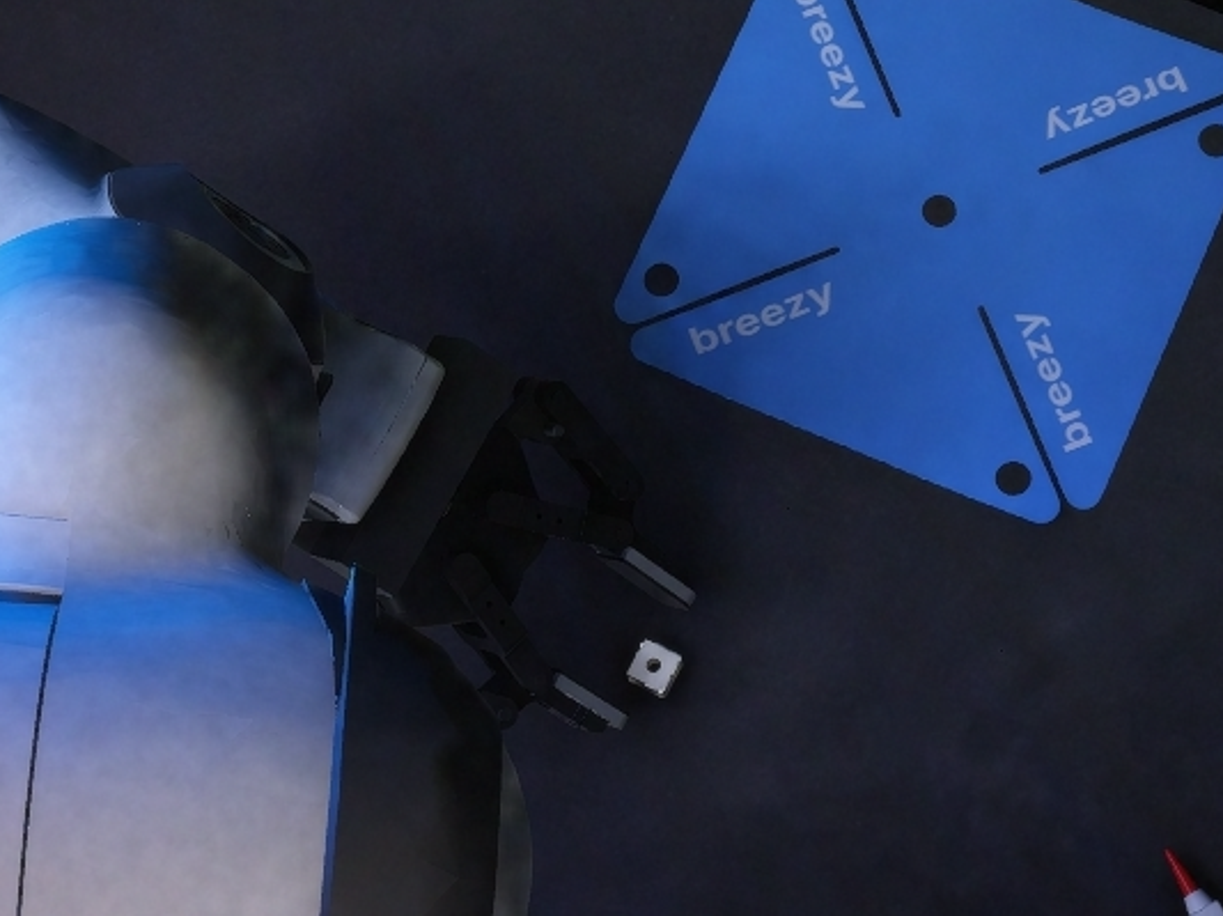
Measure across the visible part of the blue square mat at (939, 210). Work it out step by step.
True size ~ 20.9 cm
Opposite edges: (704, 111), (1178, 312)
Size in pixels = sqrt((1178 - 704)**2 + (312 - 111)**2) = 515 px
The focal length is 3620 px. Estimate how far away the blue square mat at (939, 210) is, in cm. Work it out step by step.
Distance = focal length * true size / size in pixels = 3620 * 20.9 / 515 = 146.9 cm
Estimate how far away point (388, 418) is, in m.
1.235
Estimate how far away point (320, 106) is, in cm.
148.6
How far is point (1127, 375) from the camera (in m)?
1.439
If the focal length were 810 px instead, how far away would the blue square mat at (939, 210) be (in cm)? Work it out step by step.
Distance = focal length * true size / size in pixels = 810 * 20.9 / 515 = 32.9 cm
